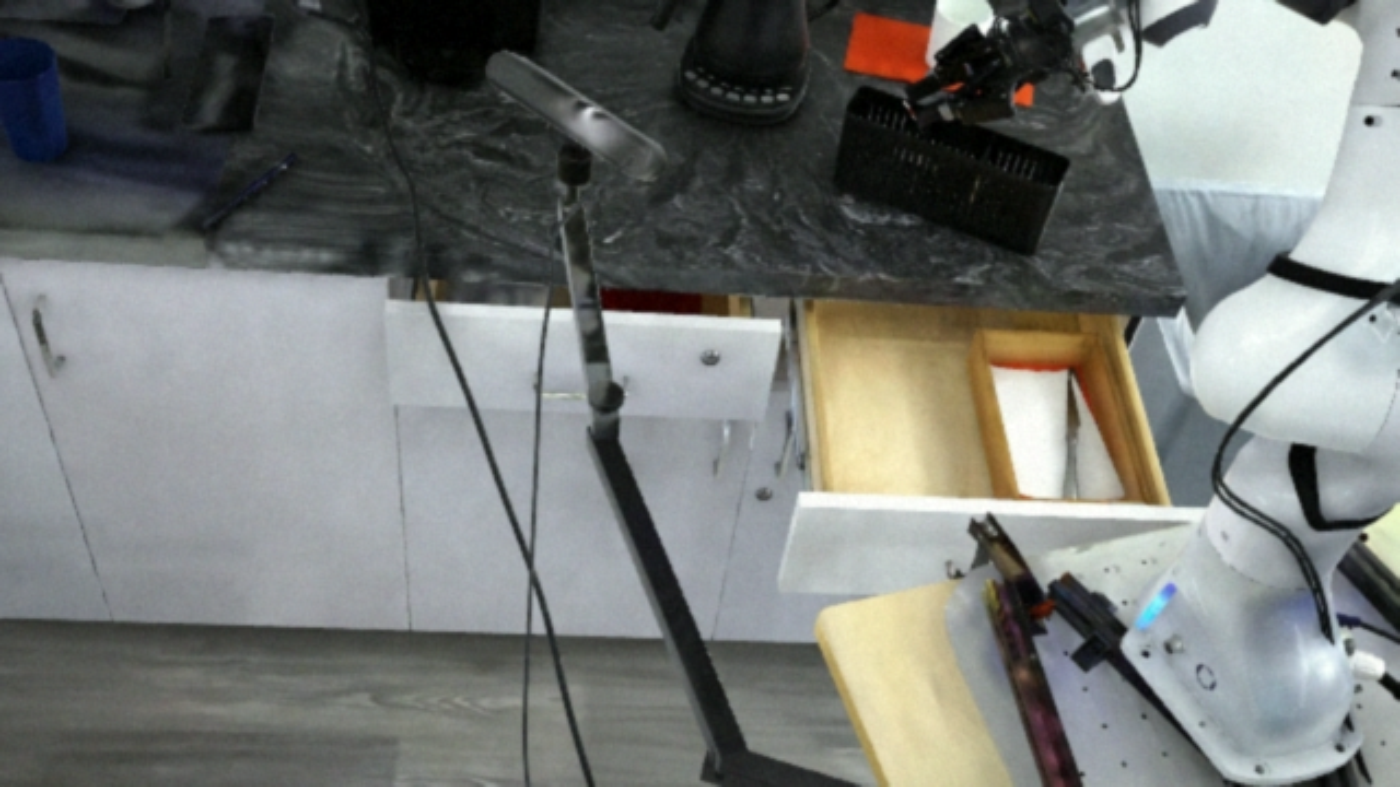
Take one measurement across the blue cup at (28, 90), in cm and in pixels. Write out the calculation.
Actual size ~ 13.4 cm
Opposite edges: (21, 37), (38, 161)
Size in pixels = sqrt((38 - 21)**2 + (161 - 37)**2) = 125 px
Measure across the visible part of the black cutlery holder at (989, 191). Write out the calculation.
Actual size ~ 25.7 cm
Opposite edges: (840, 131), (1054, 209)
Size in pixels = sqrt((1054 - 840)**2 + (209 - 131)**2) = 228 px
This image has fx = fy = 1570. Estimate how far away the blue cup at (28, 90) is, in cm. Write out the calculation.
Depth = focal length * actual size / size in pixels = 1570 * 13.4 / 125 = 168.3 cm
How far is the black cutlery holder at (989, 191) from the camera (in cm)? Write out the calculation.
Depth = focal length * actual size / size in pixels = 1570 * 25.7 / 228 = 177.0 cm
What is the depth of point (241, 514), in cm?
207.2
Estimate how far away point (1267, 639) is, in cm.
128.4
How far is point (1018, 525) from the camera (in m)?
1.635
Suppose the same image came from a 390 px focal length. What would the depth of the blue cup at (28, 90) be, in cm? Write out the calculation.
Depth = focal length * actual size / size in pixels = 390 * 13.4 / 125 = 41.8 cm
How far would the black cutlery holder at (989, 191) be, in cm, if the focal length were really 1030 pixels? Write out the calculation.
Depth = focal length * actual size / size in pixels = 1030 * 25.7 / 228 = 116.1 cm
